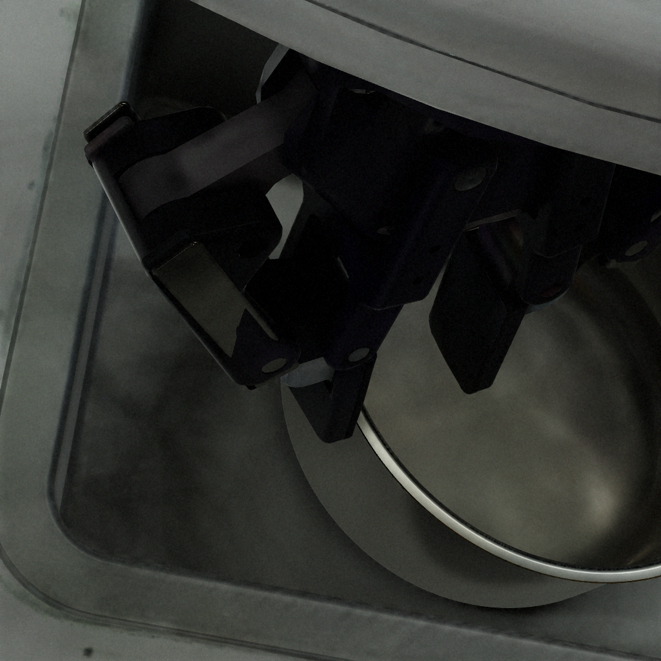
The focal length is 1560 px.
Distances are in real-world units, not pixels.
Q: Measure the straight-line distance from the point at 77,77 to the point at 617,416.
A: 0.188m.
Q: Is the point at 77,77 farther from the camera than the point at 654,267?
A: Nope.
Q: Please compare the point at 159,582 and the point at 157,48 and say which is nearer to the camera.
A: The point at 159,582.
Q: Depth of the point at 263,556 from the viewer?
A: 0.403m.
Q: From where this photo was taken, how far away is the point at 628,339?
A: 0.459m.
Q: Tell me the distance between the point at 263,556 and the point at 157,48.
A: 0.139m.
